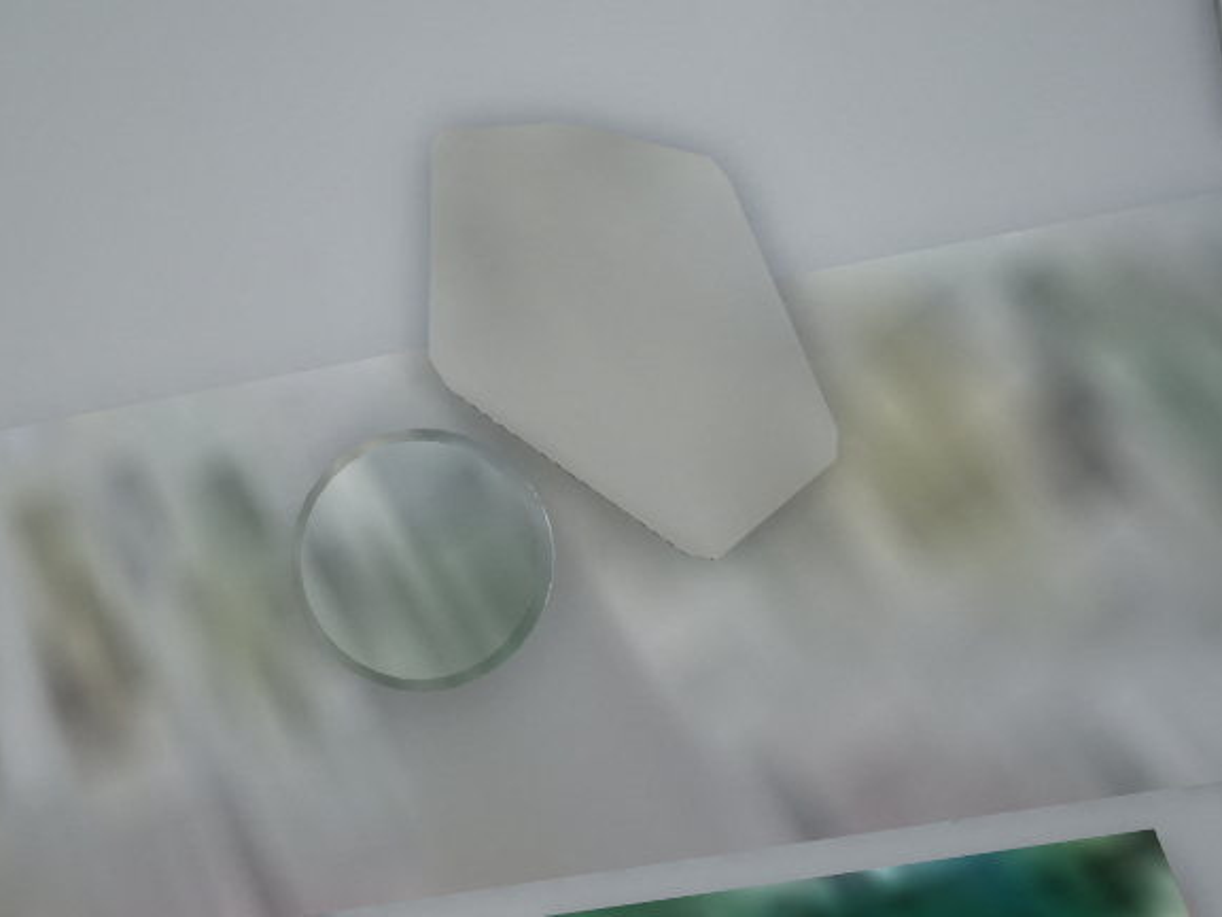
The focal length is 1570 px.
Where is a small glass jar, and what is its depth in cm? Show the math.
Location: (393, 582)
Opposite edges: (362, 676), (479, 443)
Span in pixels = sqrt((479 - 362)^2 + (676 - 443)^2) = 261 px
True span: about 5.4 cm
Depth = focal length * true span / span in pixels = 1570 * 5.4 / 261 = 32.5 cm
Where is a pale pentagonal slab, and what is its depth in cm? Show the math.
Location: (626, 357)
Opposite edges: (430, 170), (835, 452)
Span in pixels = sqrt((835 - 430)^2 + (452 - 170)^2) = 494 px
True span: about 11.1 cm
Depth = focal length * true span / span in pixels = 1570 * 11.1 / 494 = 35.3 cm
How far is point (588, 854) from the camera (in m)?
0.352
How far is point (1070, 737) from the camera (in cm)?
34.4
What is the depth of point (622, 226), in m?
0.354
